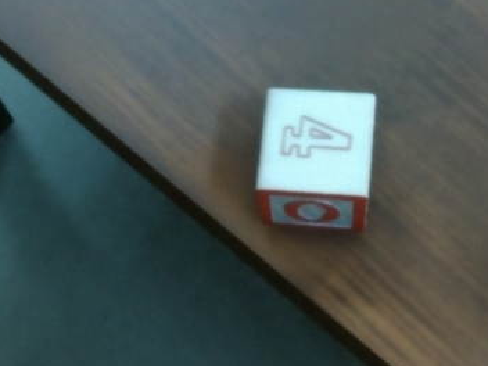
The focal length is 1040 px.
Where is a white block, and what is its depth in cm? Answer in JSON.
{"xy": [308, 132], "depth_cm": 28.1}
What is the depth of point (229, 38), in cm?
32.7
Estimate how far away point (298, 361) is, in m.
1.035
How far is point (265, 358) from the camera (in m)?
1.040
